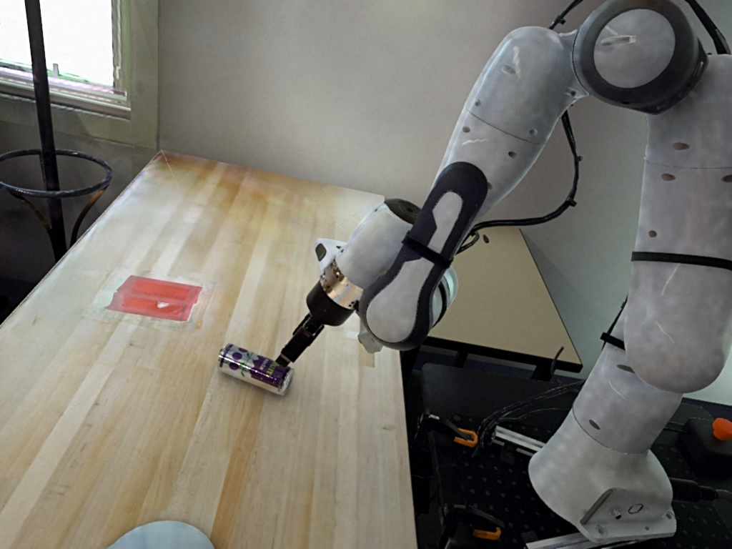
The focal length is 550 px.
The camera depth at the soda can near [277, 384] is 96 cm.
In camera coordinates, the black stand near [56, 196] has a depth of 148 cm.
The soda can near [277, 384] and the black stand near [56, 196] are 94 cm apart.
Measured from the camera, point [510, 239] is 182 cm away.
